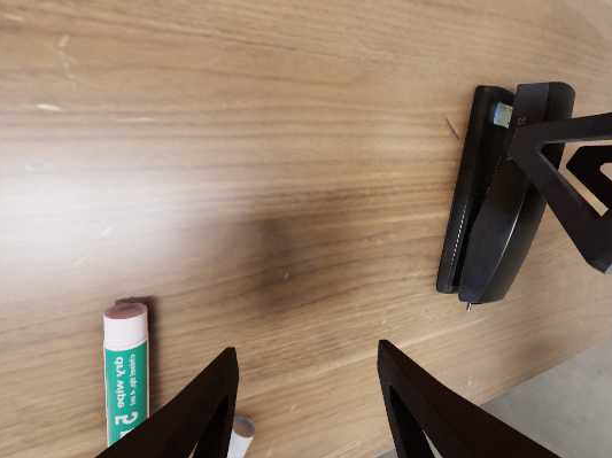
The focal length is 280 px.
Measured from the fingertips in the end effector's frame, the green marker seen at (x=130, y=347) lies 80 millimetres left, 14 millimetres down and 23 millimetres forward.
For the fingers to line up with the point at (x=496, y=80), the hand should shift 145 millimetres right.
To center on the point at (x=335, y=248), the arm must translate right.
